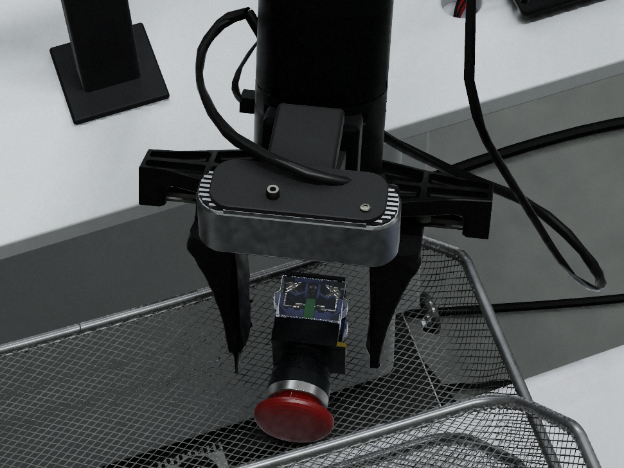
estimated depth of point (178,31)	41 inches
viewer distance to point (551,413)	28 inches
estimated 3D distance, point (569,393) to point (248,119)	10 inches
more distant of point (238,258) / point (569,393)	point (569,393)
